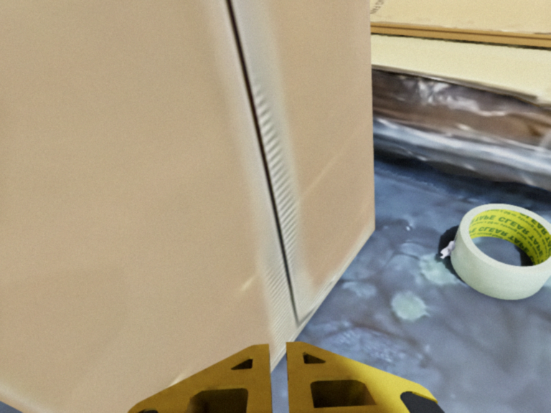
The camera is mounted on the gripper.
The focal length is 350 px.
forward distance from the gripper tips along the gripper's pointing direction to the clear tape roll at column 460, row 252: 25.4 centimetres
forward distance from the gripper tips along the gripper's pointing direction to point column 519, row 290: 21.6 centimetres
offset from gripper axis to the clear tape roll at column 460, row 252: right by 20.7 centimetres; down by 12.5 centimetres
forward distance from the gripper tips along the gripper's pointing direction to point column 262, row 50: 13.0 centimetres
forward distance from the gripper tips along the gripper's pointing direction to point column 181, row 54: 8.8 centimetres
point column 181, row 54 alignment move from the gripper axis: left by 3.6 centimetres; up by 7.2 centimetres
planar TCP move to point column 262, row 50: left by 0.3 centimetres; up by 7.4 centimetres
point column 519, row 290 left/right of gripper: right
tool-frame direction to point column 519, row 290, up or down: down
